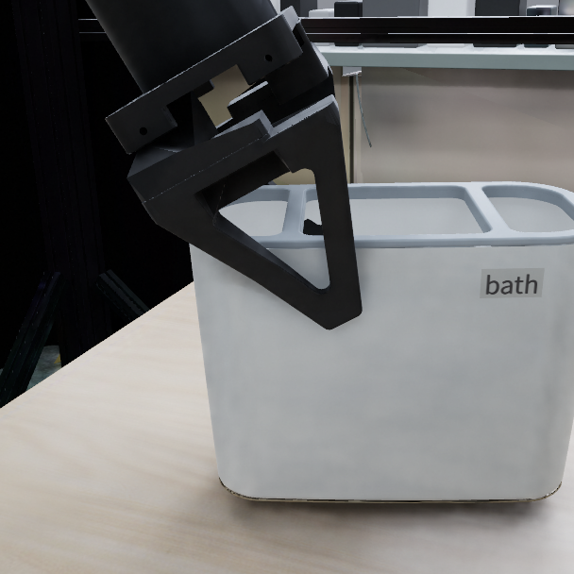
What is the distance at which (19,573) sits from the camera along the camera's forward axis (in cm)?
29.9

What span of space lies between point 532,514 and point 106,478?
0.187 metres

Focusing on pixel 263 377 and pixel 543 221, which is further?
pixel 543 221

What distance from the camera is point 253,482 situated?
0.311 metres

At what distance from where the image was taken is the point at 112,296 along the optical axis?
1.524m

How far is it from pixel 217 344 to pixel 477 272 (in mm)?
98

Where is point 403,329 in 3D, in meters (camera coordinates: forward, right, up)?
(0.276, 0.041, -0.015)

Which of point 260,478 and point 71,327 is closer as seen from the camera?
point 260,478

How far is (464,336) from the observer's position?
276 millimetres

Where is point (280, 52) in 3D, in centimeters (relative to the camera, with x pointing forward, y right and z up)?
(23.2, -0.2, 7.0)

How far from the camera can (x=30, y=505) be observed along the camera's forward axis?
0.338 meters

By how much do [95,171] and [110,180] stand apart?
0.045 meters

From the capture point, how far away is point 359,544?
1.010 ft

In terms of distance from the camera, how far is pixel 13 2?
136.0cm

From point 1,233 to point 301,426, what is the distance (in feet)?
5.002

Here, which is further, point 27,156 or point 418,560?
point 27,156

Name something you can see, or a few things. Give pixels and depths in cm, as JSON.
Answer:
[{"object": "toothbrush holder", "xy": [434, 421], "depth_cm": 29.2}]

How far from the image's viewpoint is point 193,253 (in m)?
0.285
